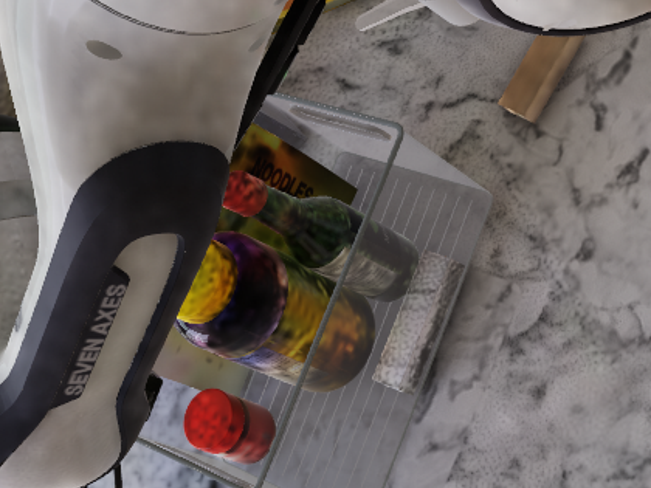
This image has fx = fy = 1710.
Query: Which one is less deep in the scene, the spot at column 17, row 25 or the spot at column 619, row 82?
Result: spot at column 17, row 25
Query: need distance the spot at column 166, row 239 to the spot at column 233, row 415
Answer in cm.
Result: 54.2
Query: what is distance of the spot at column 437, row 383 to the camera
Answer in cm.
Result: 115.1
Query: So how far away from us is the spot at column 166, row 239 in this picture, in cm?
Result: 64.4
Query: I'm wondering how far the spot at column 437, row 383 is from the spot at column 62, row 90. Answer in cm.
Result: 59.1
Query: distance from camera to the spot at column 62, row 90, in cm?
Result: 60.4
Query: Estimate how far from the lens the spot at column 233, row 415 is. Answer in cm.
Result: 117.3
